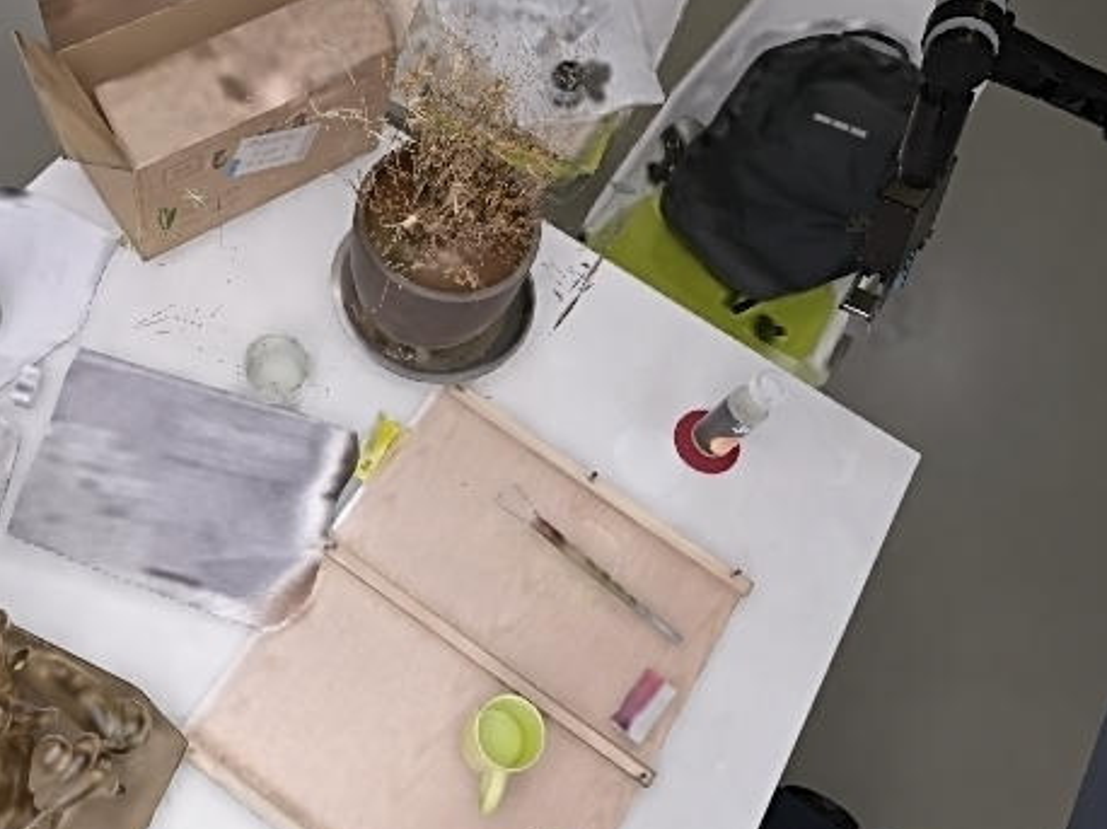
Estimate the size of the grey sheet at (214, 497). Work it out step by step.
Actual span ~ 36.2 cm
Edges: (43, 435), (325, 538)
Span in pixels = sqrt((325 - 43)**2 + (538 - 435)**2) = 300 px
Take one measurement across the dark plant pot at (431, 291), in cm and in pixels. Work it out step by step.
Actual span ~ 22.0 cm
Edges: (380, 159), (541, 243)
Span in pixels = sqrt((541 - 380)**2 + (243 - 159)**2) = 182 px
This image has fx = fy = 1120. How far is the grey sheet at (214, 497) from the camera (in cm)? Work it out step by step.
Depth = focal length * actual span / span in pixels = 1120 * 36.2 / 300 = 135.1 cm
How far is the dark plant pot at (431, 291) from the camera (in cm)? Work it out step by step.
Depth = focal length * actual span / span in pixels = 1120 * 22.0 / 182 = 135.4 cm
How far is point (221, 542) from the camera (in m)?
1.329
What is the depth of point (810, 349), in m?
1.907
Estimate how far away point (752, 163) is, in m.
1.871
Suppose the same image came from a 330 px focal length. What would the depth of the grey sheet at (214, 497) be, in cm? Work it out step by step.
Depth = focal length * actual span / span in pixels = 330 * 36.2 / 300 = 39.8 cm
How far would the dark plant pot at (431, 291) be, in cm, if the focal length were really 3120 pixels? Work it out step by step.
Depth = focal length * actual span / span in pixels = 3120 * 22.0 / 182 = 377.1 cm
